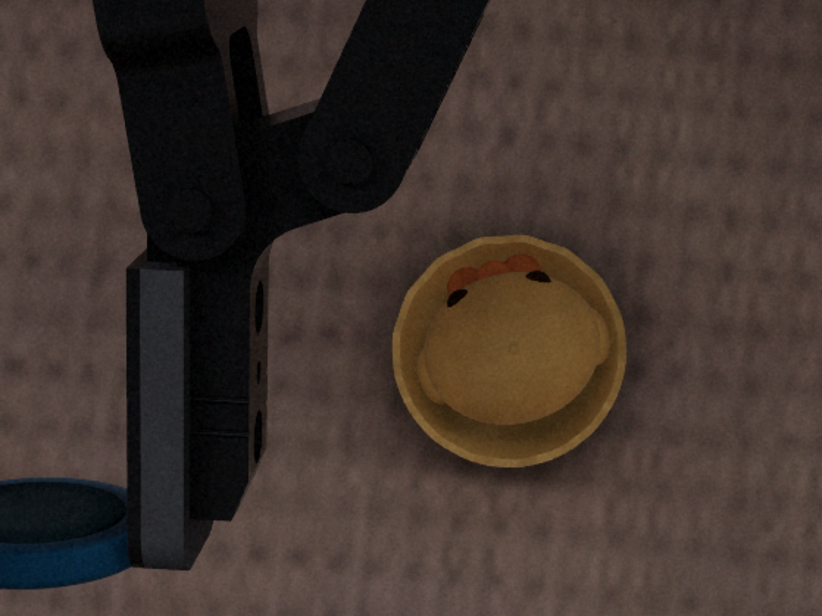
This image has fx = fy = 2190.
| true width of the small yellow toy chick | 31mm |
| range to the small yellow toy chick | 417mm |
